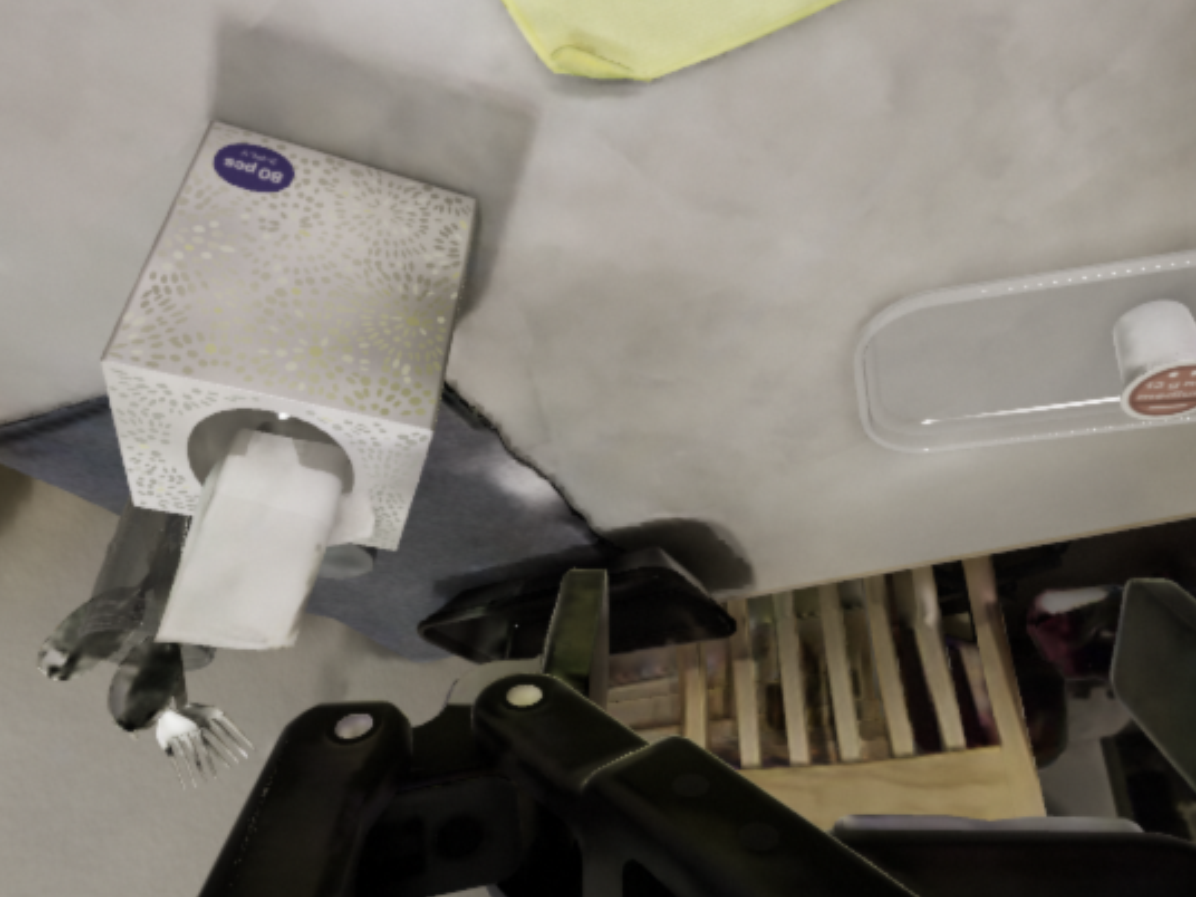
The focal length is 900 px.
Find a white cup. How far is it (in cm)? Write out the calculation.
Pixel: (1170, 373)
Endpoints: (1166, 301), (1178, 417)
Apparent size = sqrt((1178 - 1166)**2 + (417 - 301)**2) = 117 px
True size ~ 6.0 cm
Depth = focal length * true size / apparent size = 900 * 6.0 / 117 = 46.2 cm
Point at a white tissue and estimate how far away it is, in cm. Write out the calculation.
Pixel: (277, 532)
Endpoints: (195, 644), (314, 470)
Apparent size = sqrt((314 - 195)**2 + (644 - 470)**2) = 211 px
True size ~ 7.8 cm
Depth = focal length * true size / apparent size = 900 * 7.8 / 211 = 33.3 cm
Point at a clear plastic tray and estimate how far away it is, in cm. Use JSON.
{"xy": [962, 349], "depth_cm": 49.8}
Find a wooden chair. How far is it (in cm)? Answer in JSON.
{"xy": [1009, 777], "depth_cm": 99.4}
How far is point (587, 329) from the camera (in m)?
0.488
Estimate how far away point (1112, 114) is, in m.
0.372
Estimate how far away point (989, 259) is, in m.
0.442
